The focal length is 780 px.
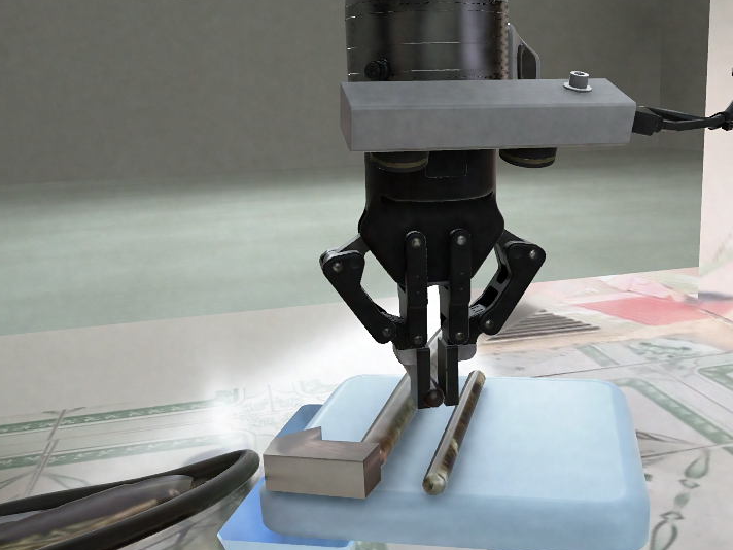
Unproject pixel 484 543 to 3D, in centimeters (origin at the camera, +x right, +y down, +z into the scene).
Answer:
(7.1, 16.1, 46.1)

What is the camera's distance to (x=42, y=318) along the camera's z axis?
1.679 metres

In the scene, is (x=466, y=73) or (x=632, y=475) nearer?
(x=466, y=73)

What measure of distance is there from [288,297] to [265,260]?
1.509 feet

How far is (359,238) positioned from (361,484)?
15.1cm

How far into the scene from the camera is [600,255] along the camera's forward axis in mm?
1991

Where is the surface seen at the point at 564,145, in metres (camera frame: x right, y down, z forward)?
(0.091, -0.059, 0.351)

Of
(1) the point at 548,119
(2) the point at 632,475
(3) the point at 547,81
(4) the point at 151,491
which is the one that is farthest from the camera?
(4) the point at 151,491

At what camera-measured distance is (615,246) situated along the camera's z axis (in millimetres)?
2101

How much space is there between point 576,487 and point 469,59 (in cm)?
26.4

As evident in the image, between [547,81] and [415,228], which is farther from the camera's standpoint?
[415,228]

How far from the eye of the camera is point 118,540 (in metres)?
0.732

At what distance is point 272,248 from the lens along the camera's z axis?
2.348m

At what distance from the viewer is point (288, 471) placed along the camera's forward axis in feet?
1.588

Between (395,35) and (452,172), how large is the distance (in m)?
0.074

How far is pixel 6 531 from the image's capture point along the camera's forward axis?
77.7 cm

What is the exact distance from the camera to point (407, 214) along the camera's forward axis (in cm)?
43.3

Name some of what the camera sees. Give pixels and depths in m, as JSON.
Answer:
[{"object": "slender metal rod", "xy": [441, 475], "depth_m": 0.471}]
